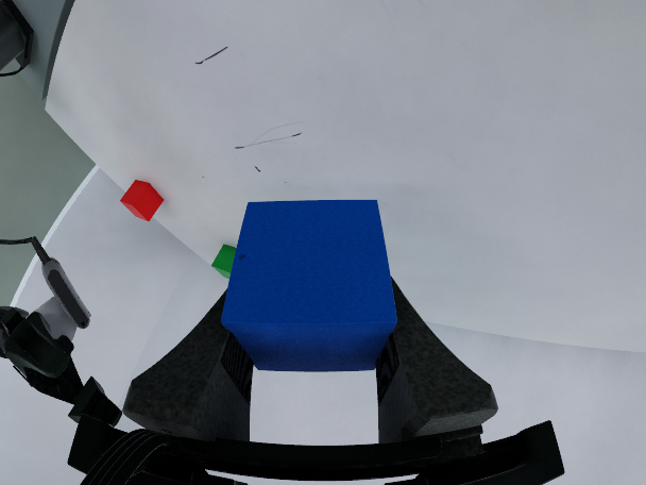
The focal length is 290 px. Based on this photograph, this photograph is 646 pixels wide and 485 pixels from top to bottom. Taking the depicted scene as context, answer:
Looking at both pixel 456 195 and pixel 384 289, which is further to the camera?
pixel 456 195

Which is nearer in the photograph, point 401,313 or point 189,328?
point 401,313

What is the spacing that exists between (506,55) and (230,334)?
0.164 m

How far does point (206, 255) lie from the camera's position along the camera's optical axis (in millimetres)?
692

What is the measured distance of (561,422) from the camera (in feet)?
0.879

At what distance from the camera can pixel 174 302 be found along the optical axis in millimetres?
775

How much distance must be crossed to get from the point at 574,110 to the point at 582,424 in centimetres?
43.7

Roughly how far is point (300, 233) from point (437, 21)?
0.385 feet

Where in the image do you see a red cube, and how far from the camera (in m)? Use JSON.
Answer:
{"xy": [146, 200], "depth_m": 0.435}

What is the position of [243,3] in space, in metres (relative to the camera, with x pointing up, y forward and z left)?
(0.138, 0.127, 0.046)

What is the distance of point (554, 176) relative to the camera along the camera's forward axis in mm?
142

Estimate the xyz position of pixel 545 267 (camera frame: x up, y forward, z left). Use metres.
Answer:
(-0.023, 0.216, -0.203)

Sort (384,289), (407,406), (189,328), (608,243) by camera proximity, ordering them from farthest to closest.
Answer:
(189,328), (608,243), (384,289), (407,406)

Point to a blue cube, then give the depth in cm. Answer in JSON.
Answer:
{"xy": [306, 269], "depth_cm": 8.8}

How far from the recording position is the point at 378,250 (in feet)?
0.301

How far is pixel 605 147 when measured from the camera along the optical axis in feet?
0.346

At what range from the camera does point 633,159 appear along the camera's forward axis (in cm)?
9.7

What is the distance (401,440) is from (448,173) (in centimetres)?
17.1

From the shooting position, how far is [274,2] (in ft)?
0.403
